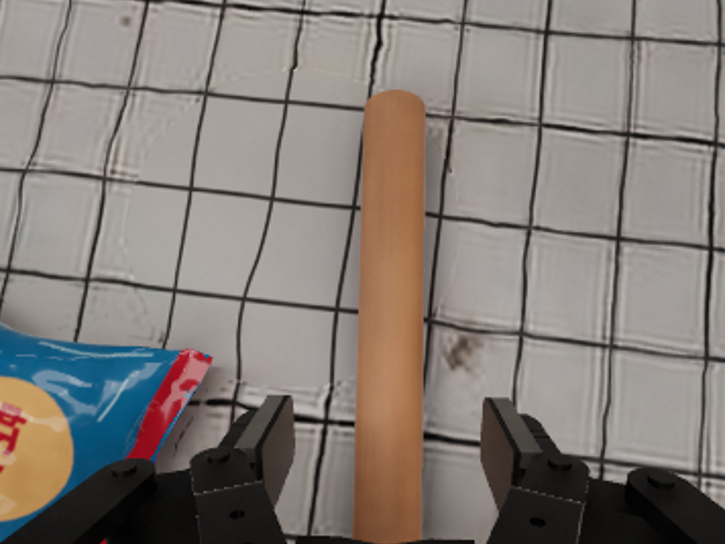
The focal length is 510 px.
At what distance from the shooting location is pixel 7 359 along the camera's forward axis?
17.9 cm

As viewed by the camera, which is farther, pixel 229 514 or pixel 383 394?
pixel 383 394

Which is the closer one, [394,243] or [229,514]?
[229,514]

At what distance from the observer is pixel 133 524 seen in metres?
0.098

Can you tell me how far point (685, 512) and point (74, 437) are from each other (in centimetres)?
18.5

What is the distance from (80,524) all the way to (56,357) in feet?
0.382

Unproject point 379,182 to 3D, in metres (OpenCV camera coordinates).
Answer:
(0.007, -0.033, 0.209)

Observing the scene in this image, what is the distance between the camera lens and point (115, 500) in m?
0.092

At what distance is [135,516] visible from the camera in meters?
0.098

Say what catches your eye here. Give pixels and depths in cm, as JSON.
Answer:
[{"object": "wooden stick", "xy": [379, 453], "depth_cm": 17.7}]

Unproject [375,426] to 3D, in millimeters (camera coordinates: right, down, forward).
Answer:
(5, 58, 180)

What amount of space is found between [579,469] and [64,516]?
101 mm

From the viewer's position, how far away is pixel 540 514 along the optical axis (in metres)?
0.078

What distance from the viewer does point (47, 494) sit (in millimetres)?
171

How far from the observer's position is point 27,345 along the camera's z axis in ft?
0.608

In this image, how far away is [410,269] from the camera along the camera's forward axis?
199 millimetres

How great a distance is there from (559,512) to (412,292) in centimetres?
12.2
